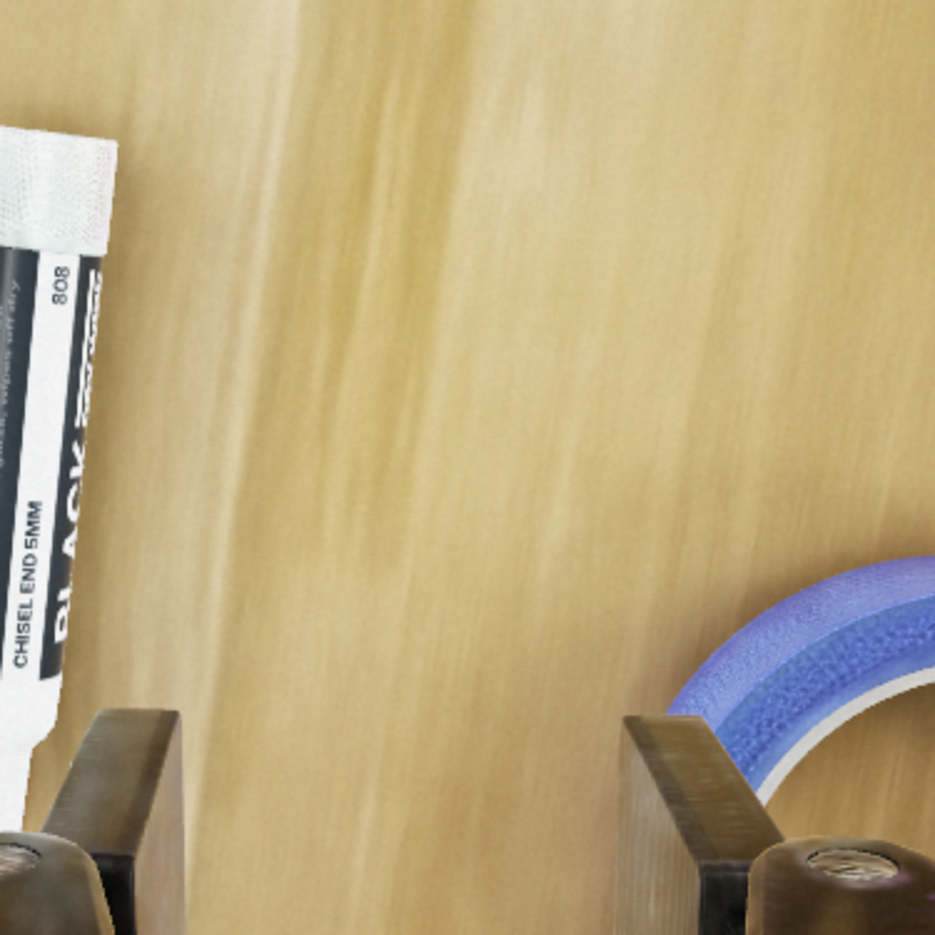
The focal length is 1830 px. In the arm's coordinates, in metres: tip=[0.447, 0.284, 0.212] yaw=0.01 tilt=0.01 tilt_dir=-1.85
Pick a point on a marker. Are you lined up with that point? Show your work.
Marker: pixel (26, 512)
Where the gripper would land: (381, 543)
Error right in the picture ~ -0.053 m
Error up in the picture ~ 0.008 m
Picture right, in the arm's axes = (cos(yaw), sin(yaw)) = (cos(0.01), sin(0.01)) = (1.000, 0.010)
Picture up, in the arm's axes = (-sin(yaw), cos(yaw)) = (-0.010, 1.000)
Move = error right * picture right + error up * picture up = -0.053 * (1.000, 0.010) + 0.008 * (-0.010, 1.000) = (-0.053, 0.007) m
New position = tip + move = (0.447, 0.284) + (-0.053, 0.007) = (0.394, 0.291) m
Distance to move = sqrt((-0.053)**2 + 0.007**2) = 0.053 m
Lined up (within 0.02 m)? 0.053 >= 0.02, so no
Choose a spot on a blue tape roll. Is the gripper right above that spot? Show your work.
Blue tape roll: pixel (893, 619)
Where the gripper would land: (381, 543)
Error right in the picture ~ 0.073 m
Error up in the picture ~ -0.007 m
Picture right, in the arm's axes = (cos(yaw), sin(yaw)) = (cos(0.01), sin(0.01)) = (1.000, 0.010)
Picture up, in the arm's axes = (-sin(yaw), cos(yaw)) = (-0.010, 1.000)
Move = error right * picture right + error up * picture up = 0.073 * (1.000, 0.010) + (-0.007) * (-0.010, 1.000) = (0.073, -0.006) m
New position = tip + move = (0.447, 0.284) + (0.073, -0.006) = (0.520, 0.278) m
Distance to move = sqrt(0.073**2 + (-0.006)**2) = 0.073 m
Lined up (within 0.02 m)? 0.073 >= 0.02, so no
